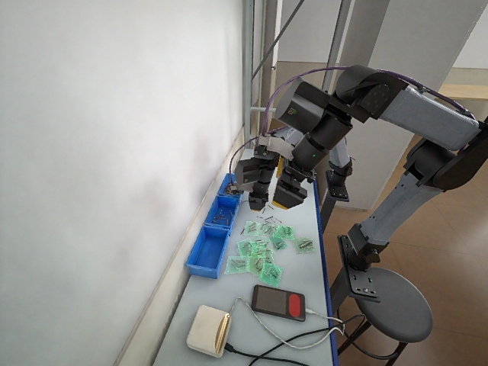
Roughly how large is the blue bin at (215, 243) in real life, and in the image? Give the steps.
Actual size: about 15.7 cm
Edge pixels: (200, 275), (214, 226)
Apparent size = sqrt((214 - 200)^2 + (275 - 226)^2) = 51 px
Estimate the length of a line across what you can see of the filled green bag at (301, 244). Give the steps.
Actual size: about 6.5 cm
Edge pixels: (294, 245), (313, 243)
Apparent size = sqrt((313 - 294)^2 + (245 - 243)^2) = 19 px
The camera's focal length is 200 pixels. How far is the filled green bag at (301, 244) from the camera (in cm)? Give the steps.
Distance from the camera = focal length * actual size / apparent size = 200 * 6.5 / 19 = 68.4 cm
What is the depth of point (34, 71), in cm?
19.0
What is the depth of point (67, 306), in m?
0.255
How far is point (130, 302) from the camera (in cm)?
37.7
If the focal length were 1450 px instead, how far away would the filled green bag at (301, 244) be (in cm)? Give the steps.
Distance from the camera = focal length * actual size / apparent size = 1450 * 6.5 / 19 = 496.1 cm
